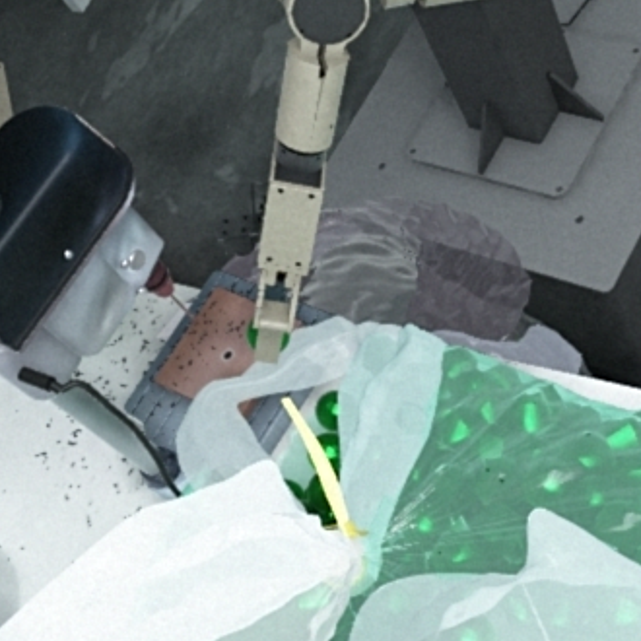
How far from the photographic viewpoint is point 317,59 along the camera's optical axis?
35.72 inches

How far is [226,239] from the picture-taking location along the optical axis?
3.334 feet

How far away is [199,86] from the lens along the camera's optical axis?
97.19 inches

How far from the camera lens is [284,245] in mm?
982

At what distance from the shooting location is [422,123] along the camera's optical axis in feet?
5.794

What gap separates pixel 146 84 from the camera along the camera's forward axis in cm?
253.2

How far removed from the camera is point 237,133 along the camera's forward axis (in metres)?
2.362

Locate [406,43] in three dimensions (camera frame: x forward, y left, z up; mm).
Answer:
(1871, -131, 406)

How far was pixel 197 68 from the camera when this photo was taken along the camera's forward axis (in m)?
2.496

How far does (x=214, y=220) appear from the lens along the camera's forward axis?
2.274 metres
